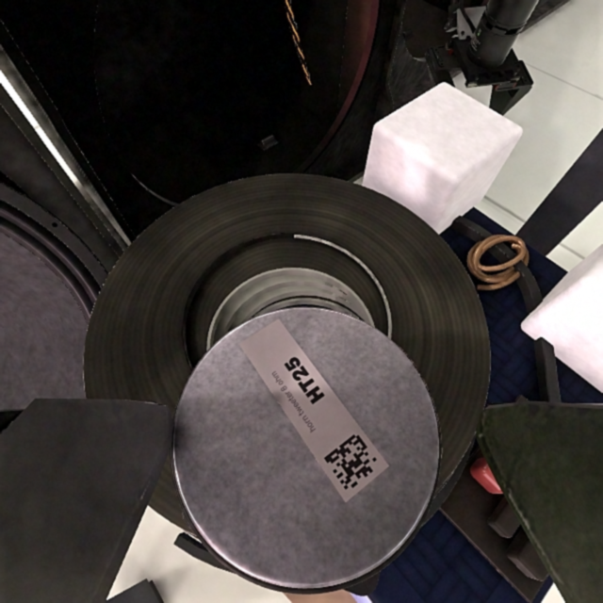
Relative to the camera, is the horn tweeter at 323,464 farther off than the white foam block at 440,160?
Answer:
no
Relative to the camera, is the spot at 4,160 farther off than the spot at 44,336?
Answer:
no
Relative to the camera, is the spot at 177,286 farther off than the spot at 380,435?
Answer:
yes
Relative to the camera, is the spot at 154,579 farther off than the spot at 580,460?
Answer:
yes
